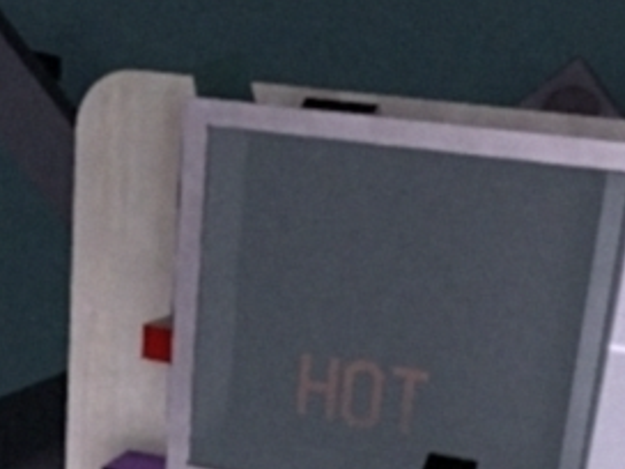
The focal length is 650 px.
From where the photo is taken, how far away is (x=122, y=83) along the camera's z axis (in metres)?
0.268

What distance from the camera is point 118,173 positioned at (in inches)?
10.70

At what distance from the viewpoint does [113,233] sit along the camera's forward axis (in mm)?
275

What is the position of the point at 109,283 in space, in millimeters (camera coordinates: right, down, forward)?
(-79, 21, 278)

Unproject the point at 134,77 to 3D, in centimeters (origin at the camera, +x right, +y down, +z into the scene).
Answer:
(-6.5, -5.8, 26.6)

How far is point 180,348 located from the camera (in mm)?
200

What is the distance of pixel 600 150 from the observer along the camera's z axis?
0.155 m

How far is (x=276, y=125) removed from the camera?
184 millimetres

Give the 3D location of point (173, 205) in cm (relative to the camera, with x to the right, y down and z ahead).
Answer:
(-5.1, -1.0, 26.5)

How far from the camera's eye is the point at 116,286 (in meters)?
0.277

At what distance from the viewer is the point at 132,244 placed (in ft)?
0.894

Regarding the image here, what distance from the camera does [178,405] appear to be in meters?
0.202
